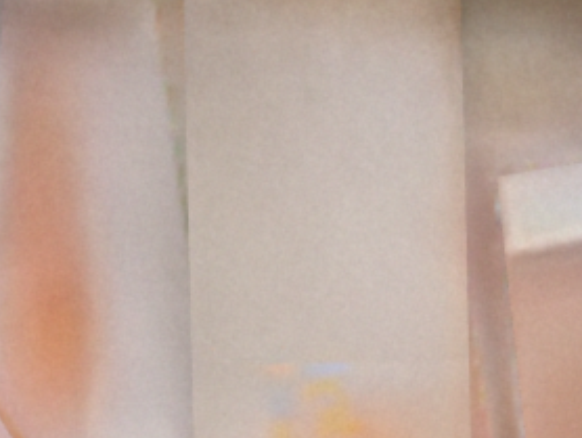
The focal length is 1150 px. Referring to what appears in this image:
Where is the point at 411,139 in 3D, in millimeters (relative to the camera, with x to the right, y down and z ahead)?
(20, -13, 188)

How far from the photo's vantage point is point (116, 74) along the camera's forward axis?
19.5cm

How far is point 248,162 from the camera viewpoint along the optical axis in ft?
0.624

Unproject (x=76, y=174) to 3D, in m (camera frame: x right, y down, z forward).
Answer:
(-0.036, -0.008, 0.197)

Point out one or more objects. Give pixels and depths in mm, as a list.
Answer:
- plastic strip (377, 426): 193 mm

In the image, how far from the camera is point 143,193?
197 millimetres

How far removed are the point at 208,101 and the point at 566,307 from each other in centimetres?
6.9

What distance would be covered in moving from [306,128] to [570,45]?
1.83 inches

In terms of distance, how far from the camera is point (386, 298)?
0.191 metres

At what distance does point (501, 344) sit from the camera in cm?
19.5

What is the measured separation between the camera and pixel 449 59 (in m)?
0.186

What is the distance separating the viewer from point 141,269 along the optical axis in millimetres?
199

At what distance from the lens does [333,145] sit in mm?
189
